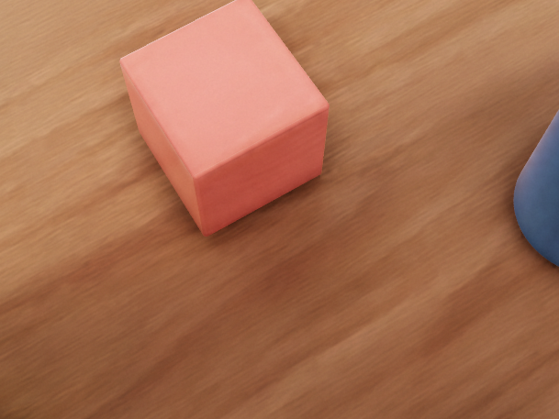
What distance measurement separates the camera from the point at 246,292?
0.598 feet

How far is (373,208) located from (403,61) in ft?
0.12

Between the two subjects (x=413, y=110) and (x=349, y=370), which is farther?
(x=413, y=110)

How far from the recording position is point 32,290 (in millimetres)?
182

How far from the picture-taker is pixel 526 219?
18.3cm

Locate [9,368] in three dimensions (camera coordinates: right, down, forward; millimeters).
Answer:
(-53, 31, 175)

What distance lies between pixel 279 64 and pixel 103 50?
0.06 m

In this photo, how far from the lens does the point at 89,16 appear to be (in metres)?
0.21

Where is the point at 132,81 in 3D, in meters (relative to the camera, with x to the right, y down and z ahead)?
(-0.028, -0.024, 0.167)

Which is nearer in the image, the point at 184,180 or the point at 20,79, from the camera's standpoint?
the point at 184,180

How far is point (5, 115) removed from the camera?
0.20 m

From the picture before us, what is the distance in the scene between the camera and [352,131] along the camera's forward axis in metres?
0.20

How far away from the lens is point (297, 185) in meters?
0.19

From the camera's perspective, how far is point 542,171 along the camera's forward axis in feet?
0.56

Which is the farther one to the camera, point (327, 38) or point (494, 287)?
point (327, 38)

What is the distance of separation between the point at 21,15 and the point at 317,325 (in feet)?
0.33

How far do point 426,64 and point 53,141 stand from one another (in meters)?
0.09

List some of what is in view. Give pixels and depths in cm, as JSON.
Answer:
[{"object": "red cube", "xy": [239, 148], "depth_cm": 16.1}]
